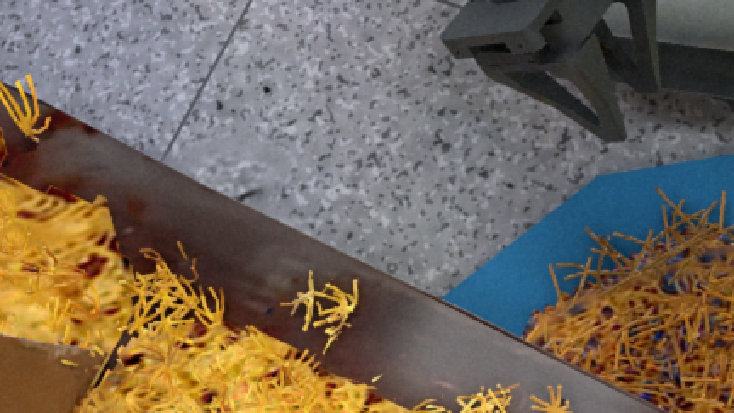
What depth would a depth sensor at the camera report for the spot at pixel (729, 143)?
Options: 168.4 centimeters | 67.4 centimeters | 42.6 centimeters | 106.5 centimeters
106.5 centimeters
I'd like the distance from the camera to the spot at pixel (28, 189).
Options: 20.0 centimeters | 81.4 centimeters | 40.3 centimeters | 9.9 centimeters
81.4 centimeters
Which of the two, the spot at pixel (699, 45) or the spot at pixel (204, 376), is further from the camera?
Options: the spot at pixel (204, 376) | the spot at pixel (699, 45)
the spot at pixel (699, 45)
